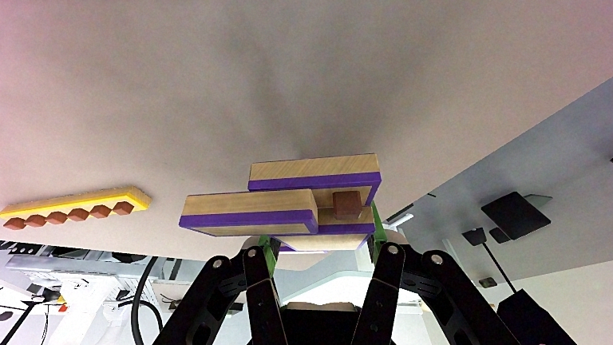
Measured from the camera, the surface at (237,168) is 8.6 inches away.
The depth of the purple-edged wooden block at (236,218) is 3.4 inches.
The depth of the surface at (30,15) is 4.5 inches.
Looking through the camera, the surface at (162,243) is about 14.3 inches away.
